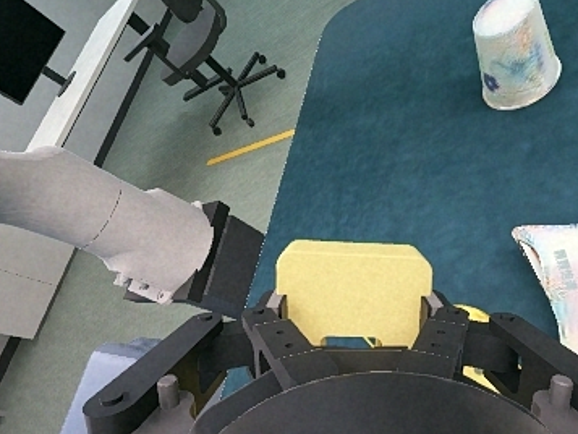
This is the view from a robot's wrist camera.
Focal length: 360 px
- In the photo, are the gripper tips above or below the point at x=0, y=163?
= below
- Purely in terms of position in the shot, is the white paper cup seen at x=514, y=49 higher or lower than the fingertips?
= higher
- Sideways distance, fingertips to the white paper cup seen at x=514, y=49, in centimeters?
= 14.9 right
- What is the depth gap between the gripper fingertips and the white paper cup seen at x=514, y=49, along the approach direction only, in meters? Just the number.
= 0.184
